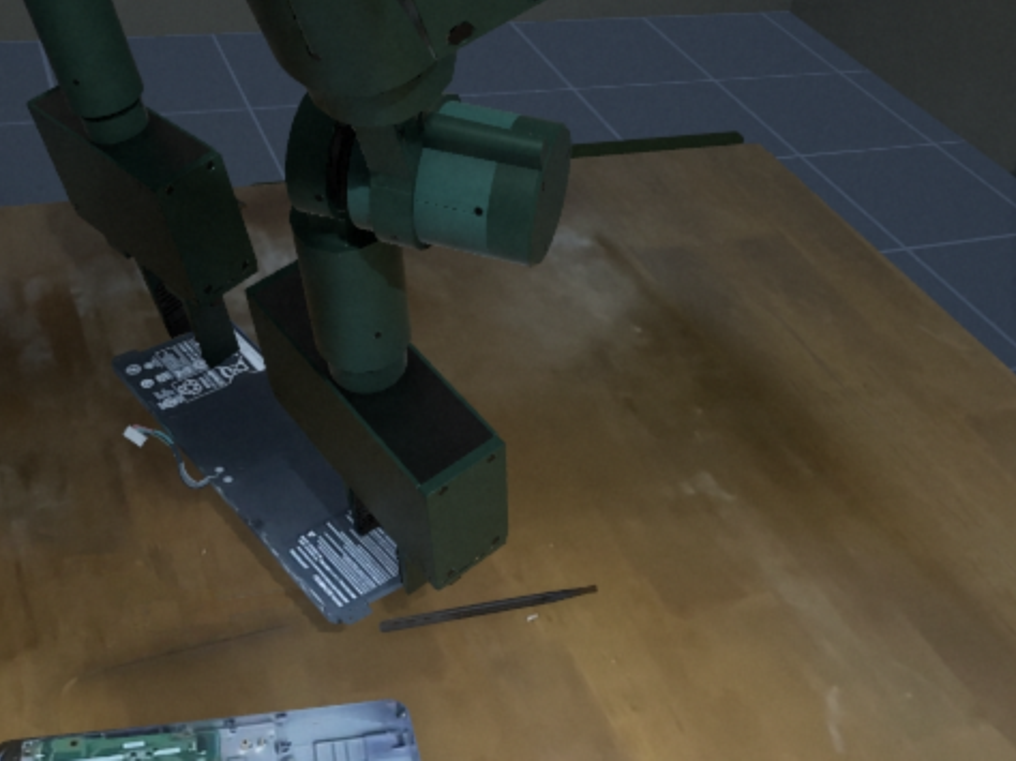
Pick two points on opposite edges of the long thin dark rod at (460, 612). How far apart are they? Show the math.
Real size ≈ 14.3 cm
Endpoints: (379, 627), (597, 588)
Size in pixels = √((597 − 379)² + (627 − 588)²) = 221 px
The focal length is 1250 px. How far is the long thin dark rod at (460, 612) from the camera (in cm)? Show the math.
Depth = focal length × real size / size in pixels = 1250 × 14.3 / 221 = 80.9 cm
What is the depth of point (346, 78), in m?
0.355
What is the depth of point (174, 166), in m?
0.685
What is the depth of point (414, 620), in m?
0.748
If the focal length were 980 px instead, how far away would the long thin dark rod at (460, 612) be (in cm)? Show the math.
Depth = focal length × real size / size in pixels = 980 × 14.3 / 221 = 63.4 cm
